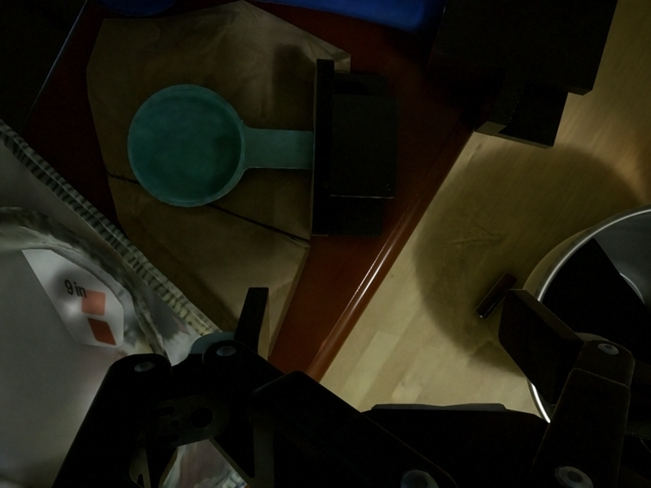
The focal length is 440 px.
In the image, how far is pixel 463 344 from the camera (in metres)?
0.440

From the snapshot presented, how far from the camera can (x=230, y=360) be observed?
0.104m

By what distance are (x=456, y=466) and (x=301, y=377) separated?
34 millimetres

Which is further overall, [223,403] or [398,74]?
[398,74]

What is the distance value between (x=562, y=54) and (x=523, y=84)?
24mm

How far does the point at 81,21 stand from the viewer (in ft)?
0.961

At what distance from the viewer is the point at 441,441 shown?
0.280ft

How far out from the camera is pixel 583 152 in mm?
424

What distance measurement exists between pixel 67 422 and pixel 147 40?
0.870 ft

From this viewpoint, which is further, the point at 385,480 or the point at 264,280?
the point at 264,280

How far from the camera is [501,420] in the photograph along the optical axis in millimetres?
92

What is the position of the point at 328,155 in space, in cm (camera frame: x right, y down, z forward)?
(0.2, -4.8, 23.5)

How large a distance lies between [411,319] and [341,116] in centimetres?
26.7

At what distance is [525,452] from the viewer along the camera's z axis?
83mm

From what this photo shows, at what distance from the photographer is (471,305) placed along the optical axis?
0.438m

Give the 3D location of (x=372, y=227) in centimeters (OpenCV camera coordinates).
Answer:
(3.0, -1.0, 27.3)

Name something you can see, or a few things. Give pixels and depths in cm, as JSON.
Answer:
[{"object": "battery", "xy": [484, 312], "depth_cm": 42.3}, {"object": "turquoise scoop", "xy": [356, 162], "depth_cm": 23.6}]

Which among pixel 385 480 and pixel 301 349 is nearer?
pixel 385 480
